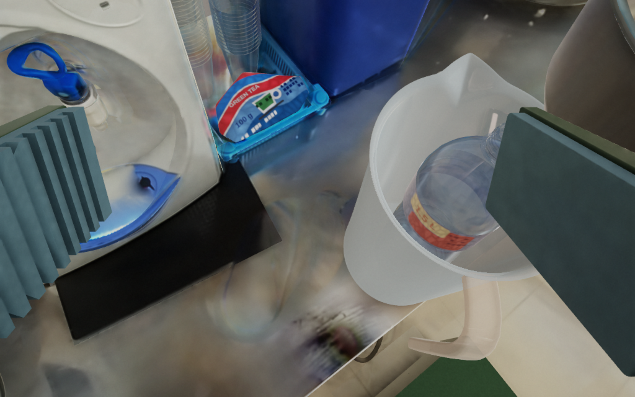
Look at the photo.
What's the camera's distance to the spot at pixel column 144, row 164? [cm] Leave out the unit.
49.7
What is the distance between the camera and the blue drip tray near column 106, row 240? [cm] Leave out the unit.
47.0
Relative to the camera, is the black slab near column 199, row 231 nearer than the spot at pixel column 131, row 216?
No
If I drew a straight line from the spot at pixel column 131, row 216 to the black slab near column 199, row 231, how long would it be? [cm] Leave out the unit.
11.1
